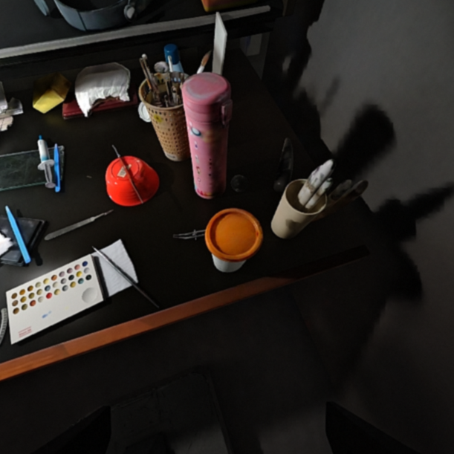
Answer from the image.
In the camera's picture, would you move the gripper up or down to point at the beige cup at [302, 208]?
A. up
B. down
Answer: A. up
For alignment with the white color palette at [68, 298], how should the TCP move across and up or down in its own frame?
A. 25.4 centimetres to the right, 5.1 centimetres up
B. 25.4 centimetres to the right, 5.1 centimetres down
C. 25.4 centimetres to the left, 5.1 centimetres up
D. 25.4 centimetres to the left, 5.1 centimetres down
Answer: D. 25.4 centimetres to the left, 5.1 centimetres down
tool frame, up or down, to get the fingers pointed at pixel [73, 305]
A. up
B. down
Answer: B. down
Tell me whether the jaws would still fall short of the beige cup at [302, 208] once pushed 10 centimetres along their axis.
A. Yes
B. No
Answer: A. Yes
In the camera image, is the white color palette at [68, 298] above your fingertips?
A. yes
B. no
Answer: A. yes
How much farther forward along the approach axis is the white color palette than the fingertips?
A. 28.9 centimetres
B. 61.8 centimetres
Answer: A. 28.9 centimetres
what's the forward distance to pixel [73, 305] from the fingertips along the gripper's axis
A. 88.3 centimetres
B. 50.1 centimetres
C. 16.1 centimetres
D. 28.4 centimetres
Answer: D. 28.4 centimetres
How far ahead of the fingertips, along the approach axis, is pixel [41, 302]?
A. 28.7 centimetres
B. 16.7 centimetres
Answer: A. 28.7 centimetres
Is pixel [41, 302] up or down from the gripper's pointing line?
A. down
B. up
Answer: A. down
